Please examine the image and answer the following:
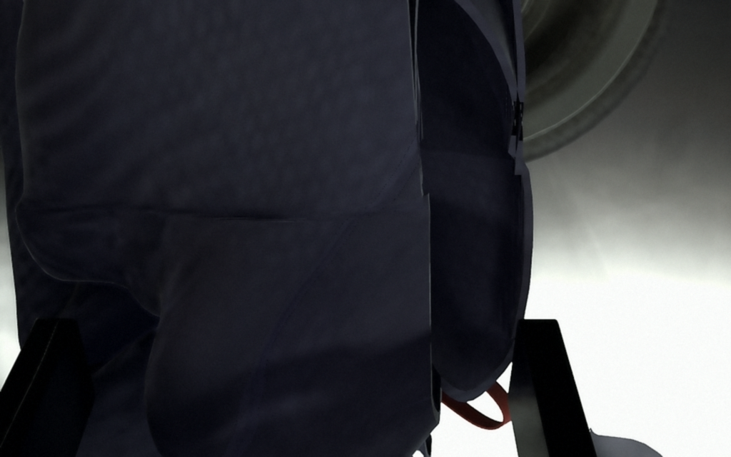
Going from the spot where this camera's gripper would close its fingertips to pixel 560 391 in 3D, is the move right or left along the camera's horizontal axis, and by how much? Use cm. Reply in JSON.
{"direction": "right", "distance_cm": 4.4}

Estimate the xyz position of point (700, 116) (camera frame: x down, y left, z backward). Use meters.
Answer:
(-0.030, -0.089, -0.225)

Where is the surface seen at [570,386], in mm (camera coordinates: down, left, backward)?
(26, -33, -137)

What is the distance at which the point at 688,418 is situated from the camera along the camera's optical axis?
9.47 inches

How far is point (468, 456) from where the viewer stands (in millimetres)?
242

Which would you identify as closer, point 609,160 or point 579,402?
point 579,402

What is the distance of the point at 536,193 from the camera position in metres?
0.23

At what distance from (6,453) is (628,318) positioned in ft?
0.55

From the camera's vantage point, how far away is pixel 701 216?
0.23 metres

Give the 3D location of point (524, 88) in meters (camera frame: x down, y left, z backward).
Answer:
(-0.026, -0.030, -0.159)

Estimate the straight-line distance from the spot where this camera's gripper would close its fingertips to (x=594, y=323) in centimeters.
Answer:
10.2

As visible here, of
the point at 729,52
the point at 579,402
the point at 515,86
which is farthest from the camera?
the point at 729,52

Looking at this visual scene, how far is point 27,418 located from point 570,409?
0.09 meters

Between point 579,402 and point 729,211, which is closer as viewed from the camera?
point 579,402

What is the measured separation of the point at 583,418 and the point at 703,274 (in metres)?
0.12

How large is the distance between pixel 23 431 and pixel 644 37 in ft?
0.58

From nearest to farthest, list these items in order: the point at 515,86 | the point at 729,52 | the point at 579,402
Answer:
the point at 579,402, the point at 515,86, the point at 729,52

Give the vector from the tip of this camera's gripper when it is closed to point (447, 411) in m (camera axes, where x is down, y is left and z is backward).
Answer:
(0.035, -0.036, -0.072)

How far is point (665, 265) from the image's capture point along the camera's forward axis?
0.23 meters

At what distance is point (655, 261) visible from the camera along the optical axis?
232mm

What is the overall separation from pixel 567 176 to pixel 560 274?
1.07 inches

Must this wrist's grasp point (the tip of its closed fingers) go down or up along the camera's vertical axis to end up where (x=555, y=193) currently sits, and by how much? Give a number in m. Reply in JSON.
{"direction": "up", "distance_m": 0.027}

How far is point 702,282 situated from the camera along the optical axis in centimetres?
23.3

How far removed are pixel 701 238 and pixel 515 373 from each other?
101 millimetres

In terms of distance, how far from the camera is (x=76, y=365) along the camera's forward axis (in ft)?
0.50

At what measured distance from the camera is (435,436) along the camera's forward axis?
0.792 ft
